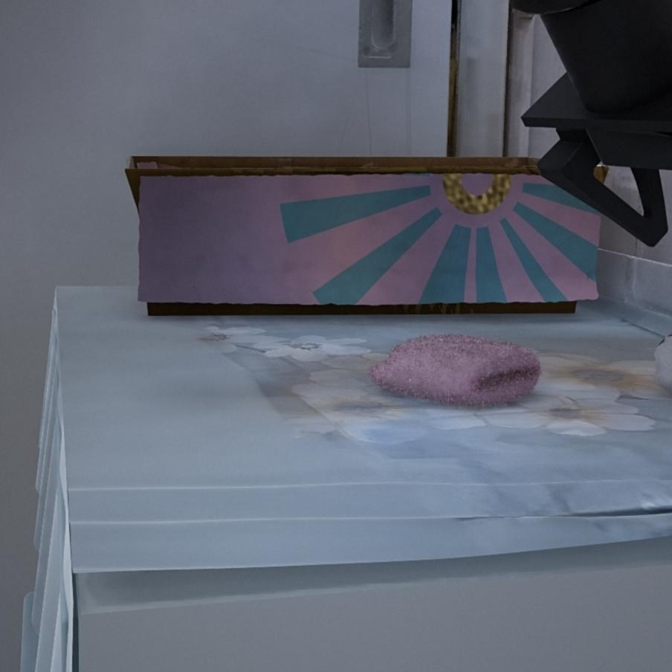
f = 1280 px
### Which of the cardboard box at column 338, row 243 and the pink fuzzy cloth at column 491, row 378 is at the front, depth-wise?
the pink fuzzy cloth

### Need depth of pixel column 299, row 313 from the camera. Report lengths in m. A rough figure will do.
0.88 m

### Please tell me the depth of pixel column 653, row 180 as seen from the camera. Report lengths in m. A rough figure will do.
0.66 m

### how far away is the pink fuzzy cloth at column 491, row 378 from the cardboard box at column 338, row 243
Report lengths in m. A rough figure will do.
0.26 m

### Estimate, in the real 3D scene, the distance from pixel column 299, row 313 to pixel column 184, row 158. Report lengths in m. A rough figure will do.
0.21 m

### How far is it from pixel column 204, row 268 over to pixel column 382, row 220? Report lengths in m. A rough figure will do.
0.12 m

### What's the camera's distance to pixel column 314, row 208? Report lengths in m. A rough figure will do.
0.85 m

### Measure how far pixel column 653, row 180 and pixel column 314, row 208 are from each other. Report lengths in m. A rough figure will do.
0.27 m

